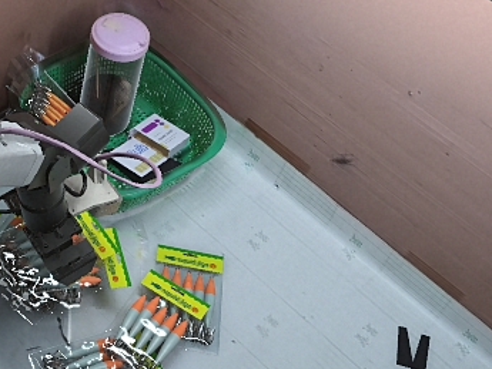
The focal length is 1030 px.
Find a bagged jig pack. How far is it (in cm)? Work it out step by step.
Location: (154, 349)
Opposite edges: (119, 308), (182, 350)
Apparent size = sqrt((182 - 119)**2 + (350 - 308)**2) = 76 px
Actual size ~ 9.9 cm
Depth = focal length * actual size / apparent size = 1030 * 9.9 / 76 = 134.2 cm
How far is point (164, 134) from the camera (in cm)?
161.2
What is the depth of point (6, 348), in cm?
135.8
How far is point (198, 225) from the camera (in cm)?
154.1
